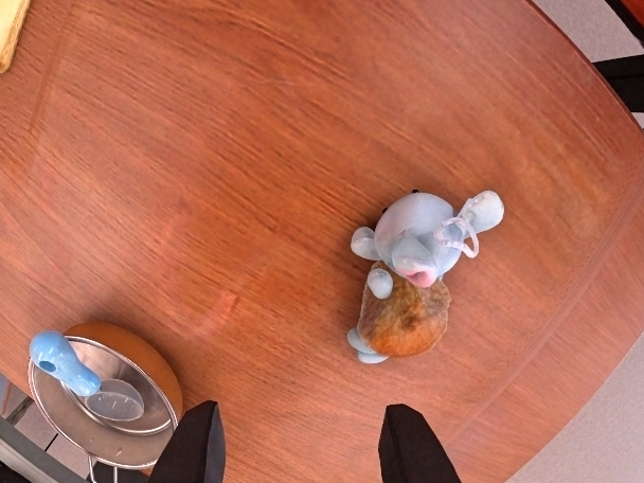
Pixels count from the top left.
Give me the range from the camera to the surface at x=591, y=405.
103.9 cm
Looking at this photo, what's the depth of the surface at x=21, y=250?
18.1 cm
Please tell me the depth of the surface at x=209, y=476 as seen from the camera.
9.3 cm
